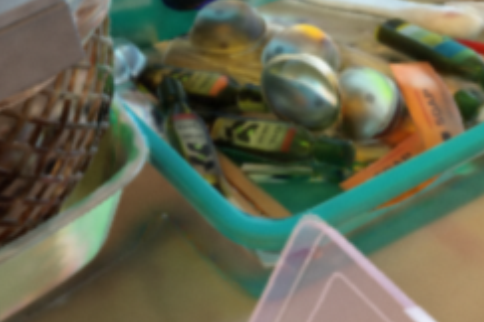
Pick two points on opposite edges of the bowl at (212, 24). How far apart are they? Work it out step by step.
Real size ~ 5.7 cm
Edge pixels: (191, 26), (266, 26)
Size in the image = 266 - 191 = 75 px
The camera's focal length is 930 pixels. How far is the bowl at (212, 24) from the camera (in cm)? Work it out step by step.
Distance = focal length * real size / size in the image = 930 * 5.7 / 75 = 70.7 cm
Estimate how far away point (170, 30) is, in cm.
73.9
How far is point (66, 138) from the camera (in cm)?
48.6
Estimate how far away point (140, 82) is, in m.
0.69
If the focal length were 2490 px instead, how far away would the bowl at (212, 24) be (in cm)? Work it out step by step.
Distance = focal length * real size / size in the image = 2490 * 5.7 / 75 = 189.2 cm
